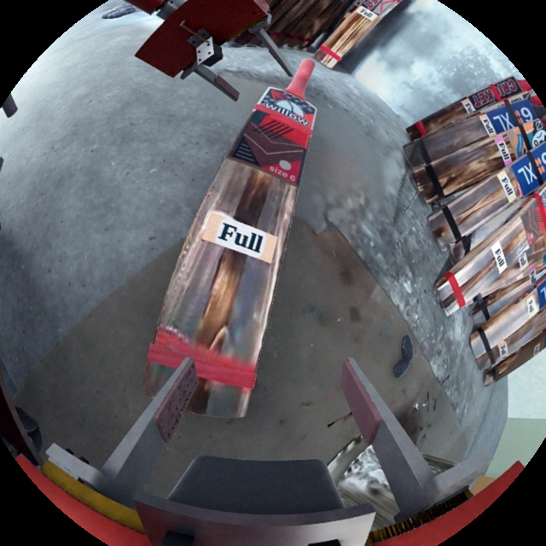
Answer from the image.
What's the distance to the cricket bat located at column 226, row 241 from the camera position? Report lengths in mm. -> 233 millimeters
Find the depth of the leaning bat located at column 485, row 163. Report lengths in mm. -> 370 millimeters
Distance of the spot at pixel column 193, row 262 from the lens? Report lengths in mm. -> 217 millimeters
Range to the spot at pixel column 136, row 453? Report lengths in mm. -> 51 millimeters
